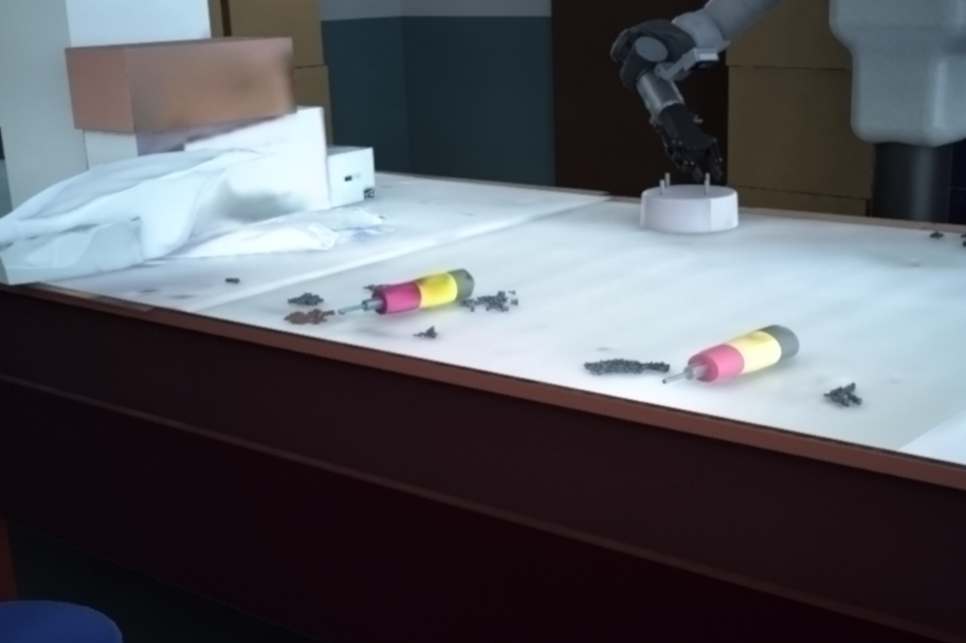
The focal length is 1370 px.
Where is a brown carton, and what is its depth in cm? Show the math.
Position in the image: (265, 65)
Edge pixels: (70, 92), (295, 77)
Apparent size = sqrt((295 - 70)^2 + (92 - 77)^2) = 225 px
Physical size: about 36.3 cm
Depth = focal length * physical size / apparent size = 1370 * 36.3 / 225 = 221.0 cm
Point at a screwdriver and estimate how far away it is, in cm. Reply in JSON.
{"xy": [780, 347], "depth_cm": 140.5}
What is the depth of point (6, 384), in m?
2.06
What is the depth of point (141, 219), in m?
2.00
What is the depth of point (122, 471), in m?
1.93
